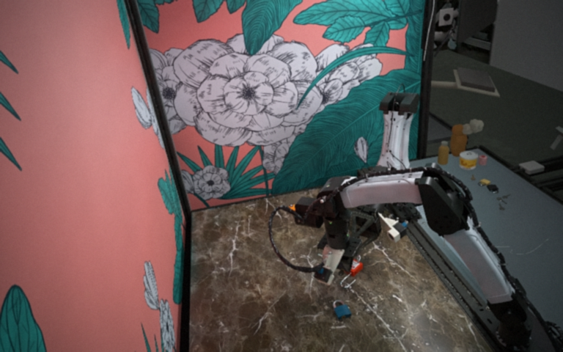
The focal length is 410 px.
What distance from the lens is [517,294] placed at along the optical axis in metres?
0.85

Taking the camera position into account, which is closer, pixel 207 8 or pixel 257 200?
pixel 207 8

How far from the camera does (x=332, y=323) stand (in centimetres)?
105.2

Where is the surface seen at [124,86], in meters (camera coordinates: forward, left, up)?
(1.083, 0.419, 0.239)

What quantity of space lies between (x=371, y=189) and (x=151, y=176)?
0.66 metres

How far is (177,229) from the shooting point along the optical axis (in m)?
1.44

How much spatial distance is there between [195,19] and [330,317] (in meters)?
1.02

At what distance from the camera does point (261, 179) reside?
1.67m

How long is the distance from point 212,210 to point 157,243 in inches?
18.16

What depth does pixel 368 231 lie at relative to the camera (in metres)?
1.20

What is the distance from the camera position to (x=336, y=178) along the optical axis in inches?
38.04

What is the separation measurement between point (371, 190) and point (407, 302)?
0.39 m

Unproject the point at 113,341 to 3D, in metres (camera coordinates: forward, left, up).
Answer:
(0.668, 0.275, -0.272)

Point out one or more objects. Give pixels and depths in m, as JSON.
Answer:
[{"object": "dark grey slab", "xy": [472, 82], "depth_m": 1.406}, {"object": "bottle", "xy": [443, 151], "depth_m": 1.647}]

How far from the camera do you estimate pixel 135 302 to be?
2.703 feet

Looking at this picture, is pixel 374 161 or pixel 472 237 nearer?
pixel 472 237

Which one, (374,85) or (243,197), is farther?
(243,197)

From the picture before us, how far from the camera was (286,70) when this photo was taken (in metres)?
1.48
